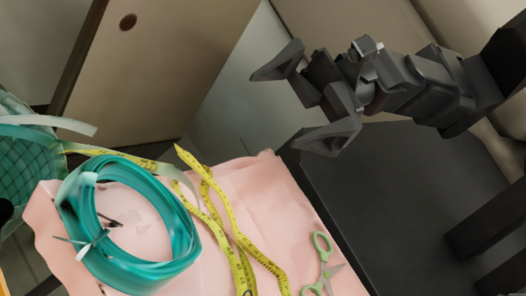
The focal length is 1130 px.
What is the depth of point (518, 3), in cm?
226.3
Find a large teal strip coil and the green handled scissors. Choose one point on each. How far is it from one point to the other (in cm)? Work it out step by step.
Large teal strip coil: pixel (85, 224), depth ≈ 118.7 cm
Green handled scissors: pixel (323, 275), depth ≈ 146.8 cm
Gap across the image ≈ 26.4 cm
Depth gap = 146.8 − 118.7 = 28.1 cm
Straight-line distance = √(gap across the image² + depth gap²) = √(26.4² + 28.1²) = 38.6 cm
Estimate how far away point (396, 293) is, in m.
1.664
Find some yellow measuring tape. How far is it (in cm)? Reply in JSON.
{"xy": [245, 272], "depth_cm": 135.4}
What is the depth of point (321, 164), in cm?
172.8
